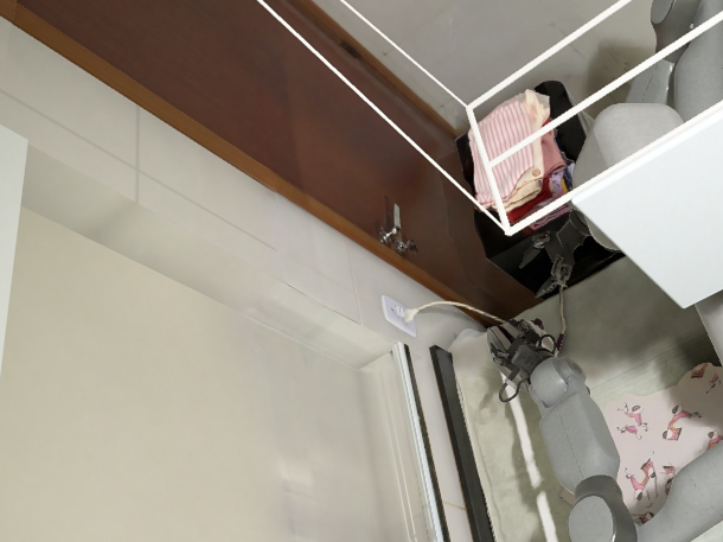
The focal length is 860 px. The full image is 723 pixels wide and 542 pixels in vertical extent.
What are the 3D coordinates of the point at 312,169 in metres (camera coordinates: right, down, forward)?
(-0.119, -0.248, 2.094)

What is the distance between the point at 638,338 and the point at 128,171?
3.608 feet

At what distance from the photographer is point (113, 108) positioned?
1574mm

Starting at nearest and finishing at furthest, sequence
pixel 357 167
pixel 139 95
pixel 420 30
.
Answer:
pixel 139 95 → pixel 357 167 → pixel 420 30

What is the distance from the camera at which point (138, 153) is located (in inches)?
61.63

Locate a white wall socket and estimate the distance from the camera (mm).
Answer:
(389,304), 2038 mm

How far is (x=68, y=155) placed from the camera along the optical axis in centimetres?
141.4

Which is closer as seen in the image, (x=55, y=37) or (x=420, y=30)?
(x=55, y=37)

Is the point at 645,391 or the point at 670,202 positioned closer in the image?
the point at 670,202

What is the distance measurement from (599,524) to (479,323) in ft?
4.06

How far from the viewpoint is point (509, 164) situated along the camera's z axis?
184.6cm

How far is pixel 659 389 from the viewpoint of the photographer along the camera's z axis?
174.8 centimetres

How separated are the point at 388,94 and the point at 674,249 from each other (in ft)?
6.88

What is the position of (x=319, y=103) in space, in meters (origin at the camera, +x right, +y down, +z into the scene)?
(-0.113, -0.451, 2.323)

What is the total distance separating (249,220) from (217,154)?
15.2 cm

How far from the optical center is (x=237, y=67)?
2051 mm

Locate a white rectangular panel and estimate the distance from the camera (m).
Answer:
(679, 208), 0.734 m

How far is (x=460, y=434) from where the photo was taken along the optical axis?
1.97 m

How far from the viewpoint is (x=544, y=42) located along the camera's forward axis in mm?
2824
